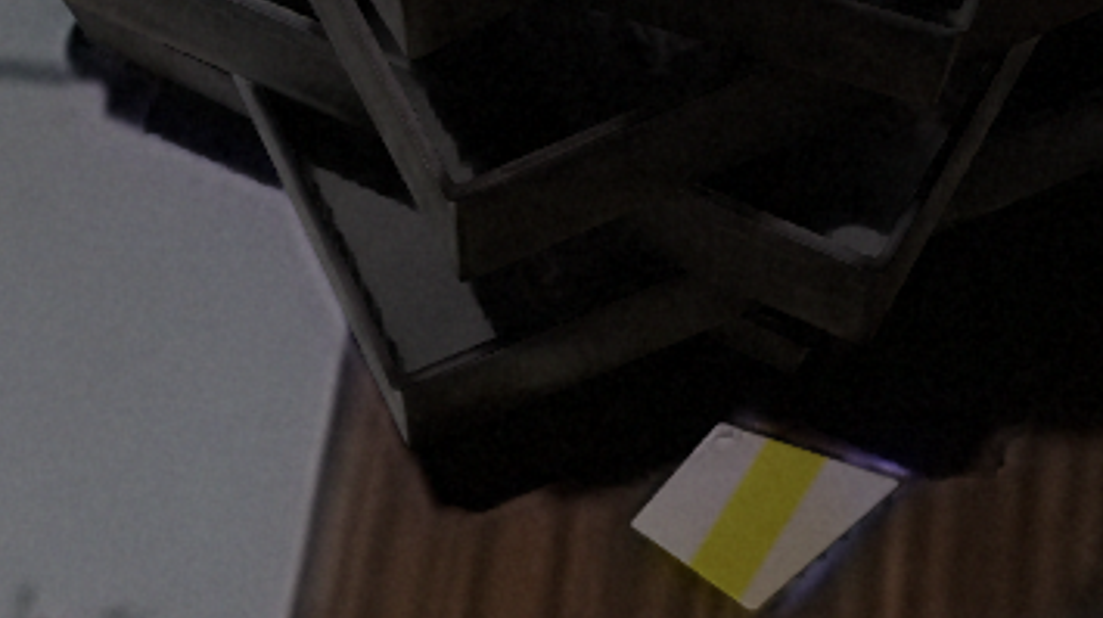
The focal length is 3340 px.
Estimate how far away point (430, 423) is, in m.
1.420
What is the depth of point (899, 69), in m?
1.208
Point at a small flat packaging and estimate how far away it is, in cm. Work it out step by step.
Location: (725, 517)
Edges: (702, 577), (810, 452)
Size in the image = sqrt((810 - 702)**2 + (577 - 452)**2) = 165 px
Actual size ~ 7.6 cm
Distance = focal length * actual size / size in the image = 3340 * 7.6 / 165 = 153.8 cm
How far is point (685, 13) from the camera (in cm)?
123.1
